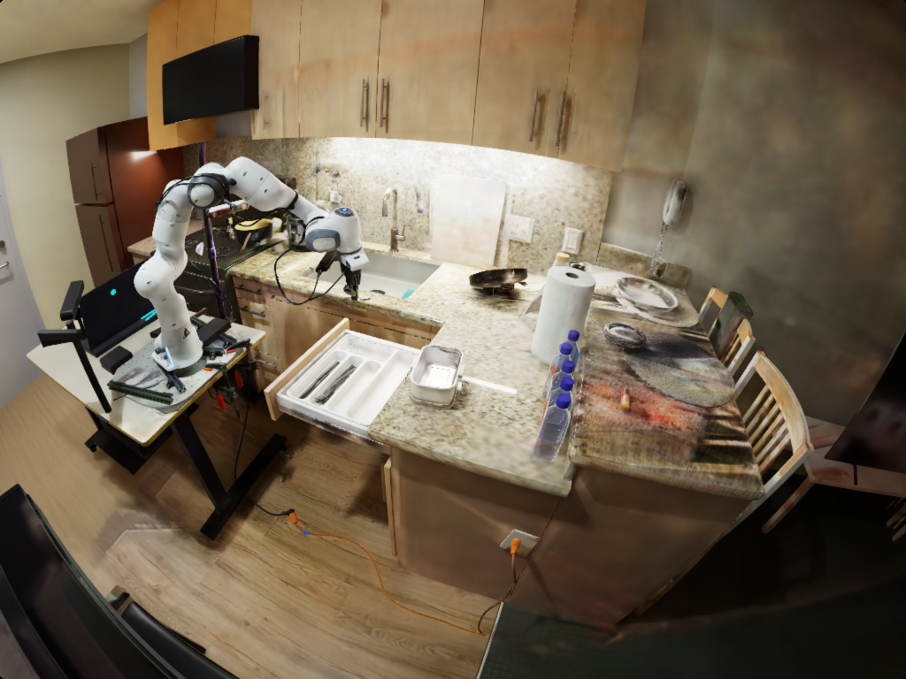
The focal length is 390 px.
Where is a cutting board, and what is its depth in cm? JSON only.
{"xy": [453, 232], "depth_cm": 178.3}
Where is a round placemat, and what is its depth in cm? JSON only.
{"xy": [682, 320], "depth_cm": 129.4}
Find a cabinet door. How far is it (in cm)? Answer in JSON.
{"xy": [436, 47], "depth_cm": 113.8}
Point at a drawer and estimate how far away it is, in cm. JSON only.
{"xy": [295, 408], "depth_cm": 106.7}
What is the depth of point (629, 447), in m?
0.758
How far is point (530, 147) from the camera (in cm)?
125.1
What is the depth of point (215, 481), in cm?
129.3
